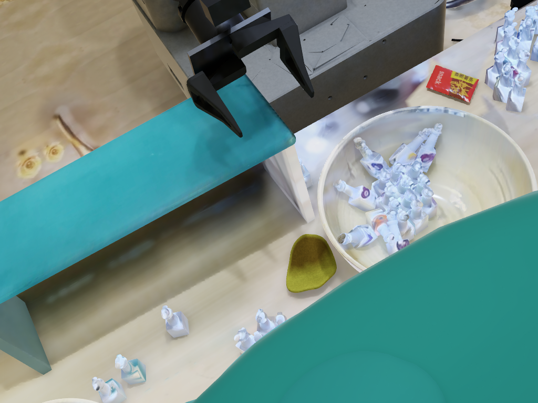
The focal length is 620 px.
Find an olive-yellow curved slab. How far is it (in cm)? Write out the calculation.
Location: (315, 271)
Opposite edges: (288, 263), (336, 263)
Size in pixels = 336 - 288 = 48 px
Physical size ~ 7.0 cm
Depth = focal length * physical size / size in pixels = 620 * 7.0 / 48 = 90.4 cm
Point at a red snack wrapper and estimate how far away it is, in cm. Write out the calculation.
Location: (463, 88)
Opposite edges: (430, 75), (474, 91)
Size in pixels = sqrt((474 - 430)**2 + (91 - 75)**2) = 47 px
Physical size ~ 7.7 cm
Depth = focal length * physical size / size in pixels = 620 * 7.7 / 47 = 101.6 cm
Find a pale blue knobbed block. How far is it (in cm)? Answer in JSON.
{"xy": [519, 94], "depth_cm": 95.8}
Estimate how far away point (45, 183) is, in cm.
81.3
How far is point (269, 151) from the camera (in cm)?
77.4
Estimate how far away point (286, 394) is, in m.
0.371
